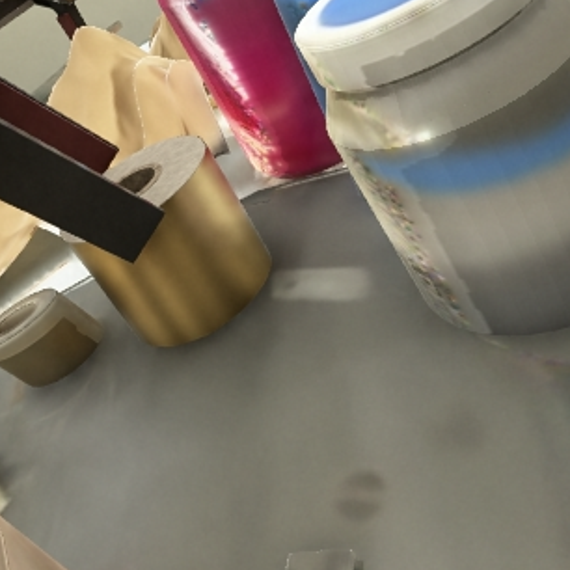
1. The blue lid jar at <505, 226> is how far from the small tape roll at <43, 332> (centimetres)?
About 20.7 cm
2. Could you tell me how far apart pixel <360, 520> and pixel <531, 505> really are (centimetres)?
About 4.5 cm
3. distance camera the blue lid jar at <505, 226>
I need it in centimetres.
About 20.0 cm
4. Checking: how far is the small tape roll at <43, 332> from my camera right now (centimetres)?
About 31.0 cm
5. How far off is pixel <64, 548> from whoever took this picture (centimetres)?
About 24.0 cm
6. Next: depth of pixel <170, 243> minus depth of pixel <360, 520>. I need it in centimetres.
About 7.4 cm
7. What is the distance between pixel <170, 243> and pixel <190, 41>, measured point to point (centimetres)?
About 11.5 cm
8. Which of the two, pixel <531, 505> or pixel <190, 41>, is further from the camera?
Pixel <190, 41>
